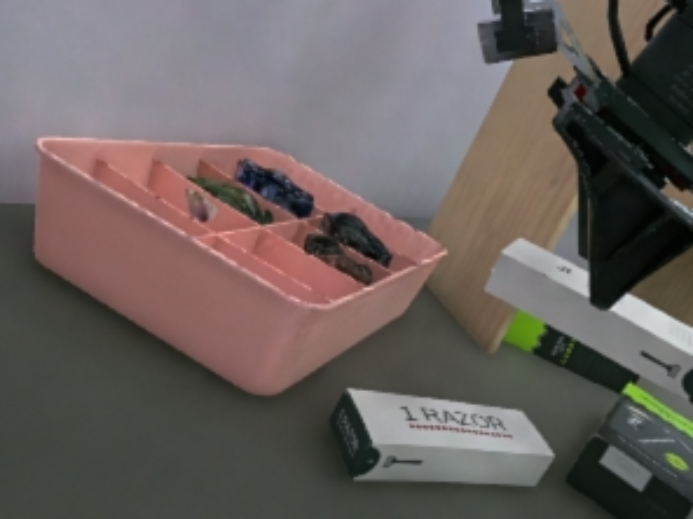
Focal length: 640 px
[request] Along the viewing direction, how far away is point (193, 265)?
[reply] Around 460 mm.
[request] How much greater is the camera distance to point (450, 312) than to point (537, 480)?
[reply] Approximately 287 mm.
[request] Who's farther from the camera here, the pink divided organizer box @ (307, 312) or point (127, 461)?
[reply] The pink divided organizer box @ (307, 312).
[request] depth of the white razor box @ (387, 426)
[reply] 428 mm, roughly.
